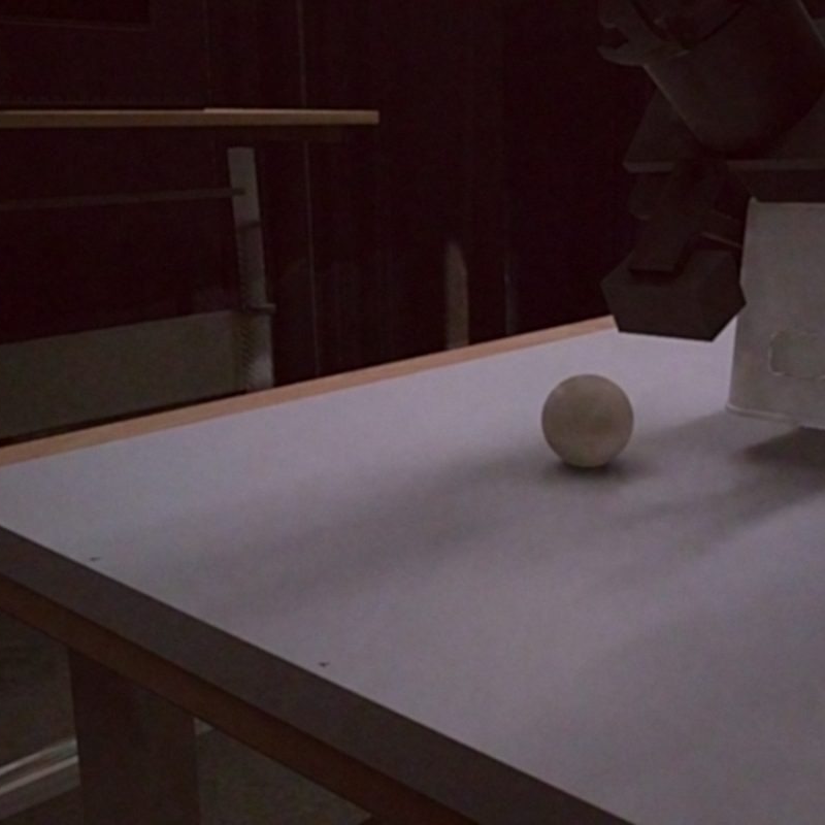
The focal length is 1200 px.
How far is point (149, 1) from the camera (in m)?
1.998
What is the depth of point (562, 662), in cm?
33.8
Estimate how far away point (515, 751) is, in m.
0.292
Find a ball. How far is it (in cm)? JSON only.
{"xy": [589, 429], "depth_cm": 49.8}
